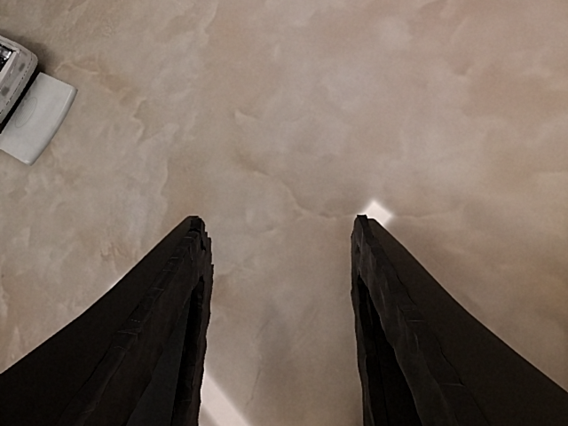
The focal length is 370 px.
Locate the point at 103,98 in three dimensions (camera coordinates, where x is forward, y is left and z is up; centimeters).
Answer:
(19.8, 9.5, 6.0)

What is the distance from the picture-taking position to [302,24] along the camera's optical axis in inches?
6.95

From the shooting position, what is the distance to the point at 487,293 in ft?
0.423

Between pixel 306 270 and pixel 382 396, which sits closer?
pixel 382 396

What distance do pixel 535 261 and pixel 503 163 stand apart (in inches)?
1.44

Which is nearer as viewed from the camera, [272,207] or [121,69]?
[272,207]

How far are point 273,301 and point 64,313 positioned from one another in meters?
0.100

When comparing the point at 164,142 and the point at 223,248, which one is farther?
the point at 164,142

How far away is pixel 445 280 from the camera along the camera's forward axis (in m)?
0.134

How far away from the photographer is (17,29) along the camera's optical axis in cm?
23.0

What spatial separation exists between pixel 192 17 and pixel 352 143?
113 millimetres

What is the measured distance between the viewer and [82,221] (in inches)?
7.15

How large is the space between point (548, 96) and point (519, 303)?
0.256ft

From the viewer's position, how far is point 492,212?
135 millimetres

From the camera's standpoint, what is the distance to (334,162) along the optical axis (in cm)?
15.5

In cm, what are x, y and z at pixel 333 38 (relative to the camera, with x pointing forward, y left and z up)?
(17.0, -2.2, 7.9)

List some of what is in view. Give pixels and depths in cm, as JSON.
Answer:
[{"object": "battery cover", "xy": [51, 98], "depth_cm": 20.4}]

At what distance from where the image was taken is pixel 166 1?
203 millimetres
